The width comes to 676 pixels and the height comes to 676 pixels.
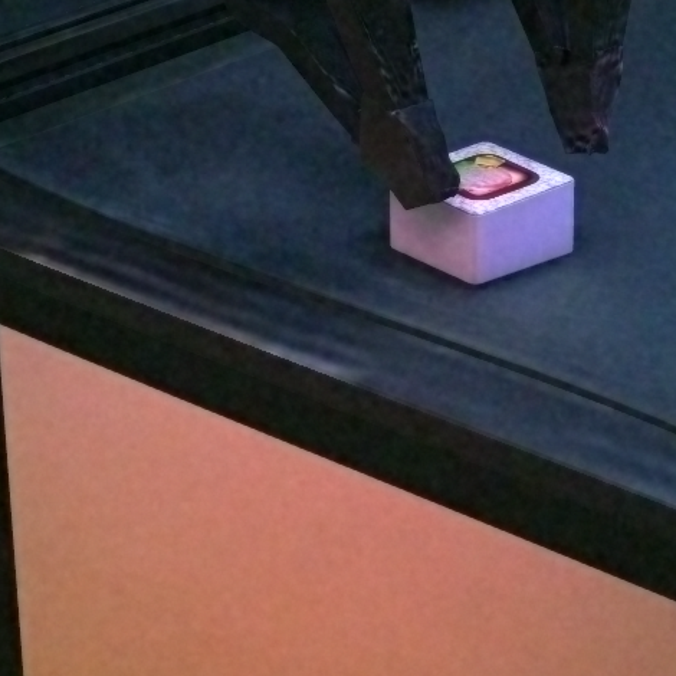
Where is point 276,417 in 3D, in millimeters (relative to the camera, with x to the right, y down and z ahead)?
(-16, 21, 781)

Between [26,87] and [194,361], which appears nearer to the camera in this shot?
[194,361]

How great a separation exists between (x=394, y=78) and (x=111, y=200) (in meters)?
0.122

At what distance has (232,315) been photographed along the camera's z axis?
794 mm

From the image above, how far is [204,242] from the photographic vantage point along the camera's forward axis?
836 millimetres

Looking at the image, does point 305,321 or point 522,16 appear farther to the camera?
point 522,16

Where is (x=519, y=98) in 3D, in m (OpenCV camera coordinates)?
(0.057, -0.075, 0.934)

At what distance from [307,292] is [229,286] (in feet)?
0.076

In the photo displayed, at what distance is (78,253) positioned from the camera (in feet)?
2.732

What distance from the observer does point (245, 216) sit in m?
0.852

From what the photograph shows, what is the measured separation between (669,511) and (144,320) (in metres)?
0.176

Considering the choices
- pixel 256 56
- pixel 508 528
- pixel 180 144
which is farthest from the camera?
pixel 256 56

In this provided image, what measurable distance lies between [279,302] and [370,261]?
0.114 feet

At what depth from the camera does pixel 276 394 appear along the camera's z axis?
0.778m

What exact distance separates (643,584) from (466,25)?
1.091 ft

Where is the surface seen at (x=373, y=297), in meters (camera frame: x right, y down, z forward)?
(0.010, -0.011, 0.801)

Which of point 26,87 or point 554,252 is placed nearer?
point 554,252

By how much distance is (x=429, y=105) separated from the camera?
786 millimetres

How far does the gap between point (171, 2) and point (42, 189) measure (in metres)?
0.123

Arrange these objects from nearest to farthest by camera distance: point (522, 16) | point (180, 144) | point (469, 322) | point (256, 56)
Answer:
point (469, 322), point (522, 16), point (180, 144), point (256, 56)

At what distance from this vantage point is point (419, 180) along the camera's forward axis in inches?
31.12

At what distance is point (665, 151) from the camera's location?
892 mm

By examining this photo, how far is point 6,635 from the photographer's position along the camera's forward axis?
115.5cm
